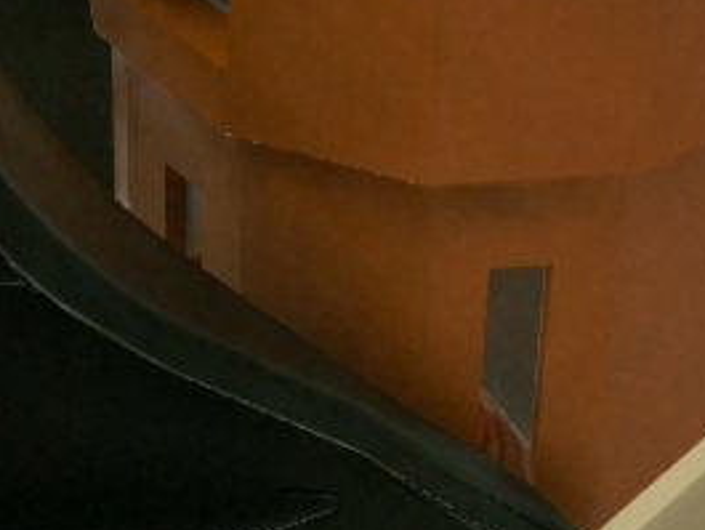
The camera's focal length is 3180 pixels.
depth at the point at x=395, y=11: 27.2 cm
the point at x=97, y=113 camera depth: 36.2 cm
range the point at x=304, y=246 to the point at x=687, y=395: 4.5 cm
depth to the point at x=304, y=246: 29.5 cm
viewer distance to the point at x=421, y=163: 28.0 cm
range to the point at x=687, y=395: 31.4 cm
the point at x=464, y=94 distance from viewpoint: 27.6 cm
